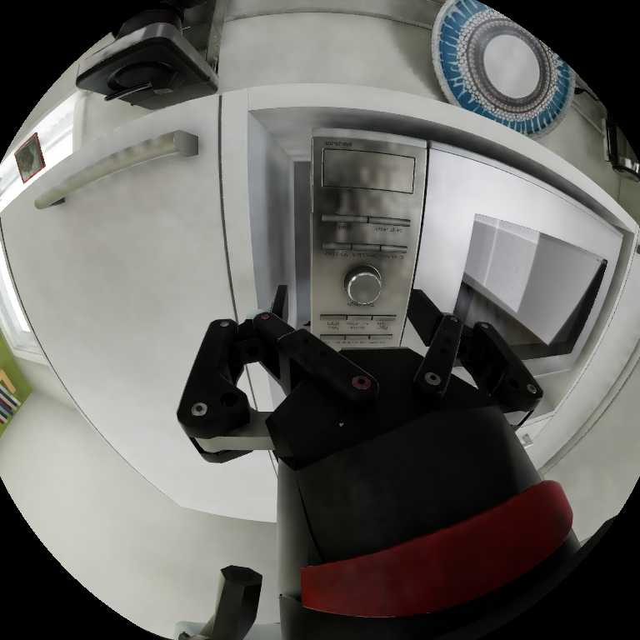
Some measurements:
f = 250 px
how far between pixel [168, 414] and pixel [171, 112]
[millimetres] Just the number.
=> 334
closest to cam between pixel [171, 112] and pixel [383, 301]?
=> pixel [171, 112]
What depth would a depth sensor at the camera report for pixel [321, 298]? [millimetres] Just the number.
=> 203
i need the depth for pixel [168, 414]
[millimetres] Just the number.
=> 270
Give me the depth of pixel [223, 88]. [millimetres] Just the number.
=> 331
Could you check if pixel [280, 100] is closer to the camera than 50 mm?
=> No.
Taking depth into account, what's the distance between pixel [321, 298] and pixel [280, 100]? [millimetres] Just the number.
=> 156
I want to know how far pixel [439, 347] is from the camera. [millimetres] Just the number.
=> 90
